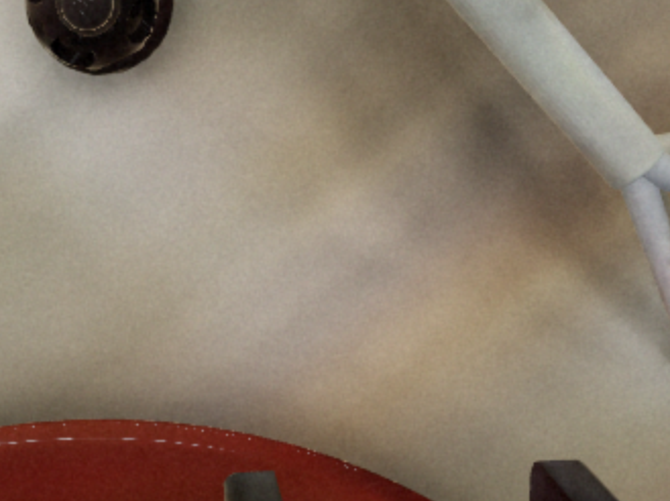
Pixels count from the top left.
the small white tripod at x=589, y=96 z-depth (m): 0.22
viewer distance to pixel x=168, y=223 (m): 0.24
depth to pixel x=624, y=19 (m): 0.25
pixel x=605, y=35 observed depth (m): 0.25
measured depth of pixel x=117, y=290 (m): 0.25
pixel x=359, y=33 z-depth (m): 0.24
